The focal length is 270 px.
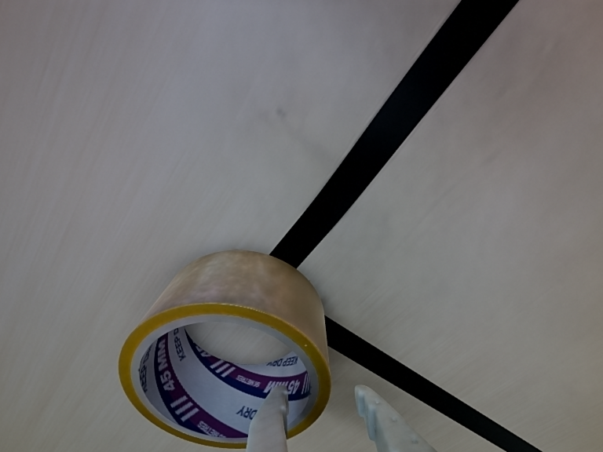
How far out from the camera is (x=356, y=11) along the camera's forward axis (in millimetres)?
101

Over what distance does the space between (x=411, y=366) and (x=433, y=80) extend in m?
0.166

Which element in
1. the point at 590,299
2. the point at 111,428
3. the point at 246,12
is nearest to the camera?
the point at 246,12

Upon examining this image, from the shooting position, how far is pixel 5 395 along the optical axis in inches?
7.43

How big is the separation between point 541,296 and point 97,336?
0.874 ft

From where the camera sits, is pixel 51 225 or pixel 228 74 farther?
pixel 51 225

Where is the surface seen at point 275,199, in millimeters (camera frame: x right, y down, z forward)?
(-12, -13, 130)

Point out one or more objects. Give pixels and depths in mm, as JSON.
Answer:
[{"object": "large yellow tape roll", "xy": [253, 299], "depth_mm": 107}]

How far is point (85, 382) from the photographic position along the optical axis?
183 millimetres

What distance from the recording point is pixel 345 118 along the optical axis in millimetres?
115

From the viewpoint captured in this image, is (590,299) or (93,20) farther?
(590,299)

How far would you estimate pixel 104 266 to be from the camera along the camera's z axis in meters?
0.146

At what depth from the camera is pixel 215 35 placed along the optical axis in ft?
0.341

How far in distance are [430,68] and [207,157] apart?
0.102 meters

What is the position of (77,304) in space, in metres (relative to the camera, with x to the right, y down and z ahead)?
(-0.132, 0.046, 0.156)

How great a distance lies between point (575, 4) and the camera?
0.099 meters

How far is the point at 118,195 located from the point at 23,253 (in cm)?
6.8

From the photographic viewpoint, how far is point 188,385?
14.8 cm
